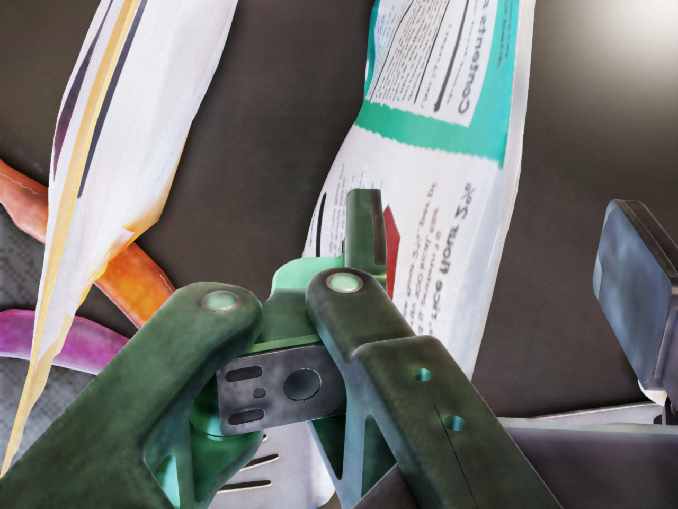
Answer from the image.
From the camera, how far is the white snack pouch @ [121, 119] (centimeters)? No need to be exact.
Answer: 19
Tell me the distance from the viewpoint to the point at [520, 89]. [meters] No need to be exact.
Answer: 0.13
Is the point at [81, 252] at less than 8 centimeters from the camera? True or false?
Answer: False.
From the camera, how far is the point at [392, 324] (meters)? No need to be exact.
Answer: 0.11
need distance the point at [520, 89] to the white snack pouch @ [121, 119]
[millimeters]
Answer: 99
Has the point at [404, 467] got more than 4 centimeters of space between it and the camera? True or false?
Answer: True.
